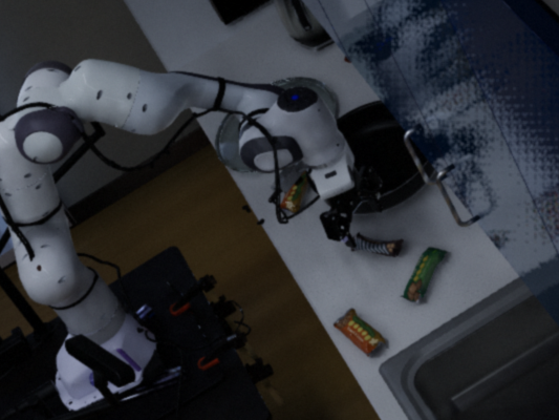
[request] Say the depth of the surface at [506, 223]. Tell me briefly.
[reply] 2.13 meters from the camera.
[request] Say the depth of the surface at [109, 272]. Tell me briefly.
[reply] 4.96 meters from the camera.
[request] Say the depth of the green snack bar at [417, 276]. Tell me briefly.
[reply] 3.18 meters from the camera.
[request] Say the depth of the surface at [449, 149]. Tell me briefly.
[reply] 2.24 meters from the camera.
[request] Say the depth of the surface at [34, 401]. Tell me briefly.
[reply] 3.09 meters from the camera.
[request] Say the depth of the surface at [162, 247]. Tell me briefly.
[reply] 4.95 meters from the camera.
